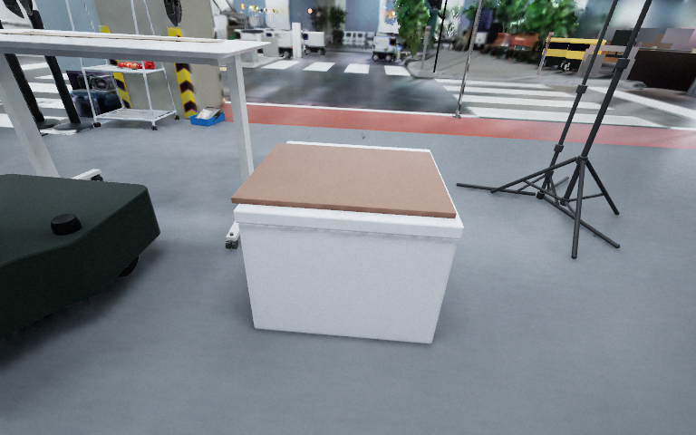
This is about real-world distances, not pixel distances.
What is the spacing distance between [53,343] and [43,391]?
0.175 m

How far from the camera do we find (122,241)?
1083 mm

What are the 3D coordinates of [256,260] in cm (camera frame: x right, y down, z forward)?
(-25.6, 12.1, 90.9)

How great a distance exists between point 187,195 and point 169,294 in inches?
32.64

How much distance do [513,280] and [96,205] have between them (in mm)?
1558

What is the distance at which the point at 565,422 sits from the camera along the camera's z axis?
0.841 meters

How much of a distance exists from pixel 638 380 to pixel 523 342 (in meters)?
0.311

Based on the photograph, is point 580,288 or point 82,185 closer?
point 82,185

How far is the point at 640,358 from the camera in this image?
1.020 m

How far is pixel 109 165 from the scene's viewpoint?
2.179m

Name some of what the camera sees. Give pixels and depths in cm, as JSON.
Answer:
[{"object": "white box", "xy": [390, 280], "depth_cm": 90.9}, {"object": "brown board", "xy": [303, 187], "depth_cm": 91.9}, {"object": "black tripod stand", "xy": [584, 158], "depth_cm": 158.5}, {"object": "rack", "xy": [143, 71], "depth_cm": 269.2}]

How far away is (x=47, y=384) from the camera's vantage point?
2.872 ft

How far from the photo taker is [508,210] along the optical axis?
184.0cm

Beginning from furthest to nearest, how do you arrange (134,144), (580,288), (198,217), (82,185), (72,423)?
(134,144) → (198,217) → (580,288) → (82,185) → (72,423)

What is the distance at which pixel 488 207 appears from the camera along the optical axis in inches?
73.57

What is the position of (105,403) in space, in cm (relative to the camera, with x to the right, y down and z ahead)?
(-62.8, 48.2, 83.8)

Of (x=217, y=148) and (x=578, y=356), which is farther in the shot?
(x=217, y=148)

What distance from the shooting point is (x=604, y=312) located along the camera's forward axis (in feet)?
3.893
